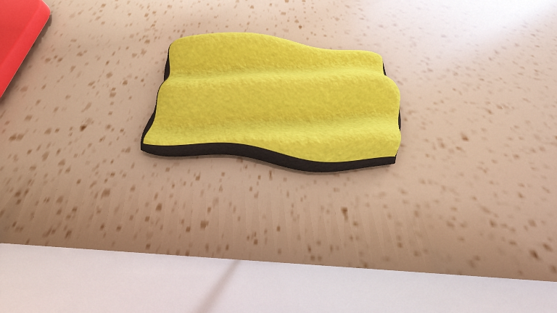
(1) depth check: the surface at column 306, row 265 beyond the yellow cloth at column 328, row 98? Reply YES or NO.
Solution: NO.
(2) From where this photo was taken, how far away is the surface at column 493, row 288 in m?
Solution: 0.123 metres.
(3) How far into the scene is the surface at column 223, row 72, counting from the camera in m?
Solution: 0.192 metres.
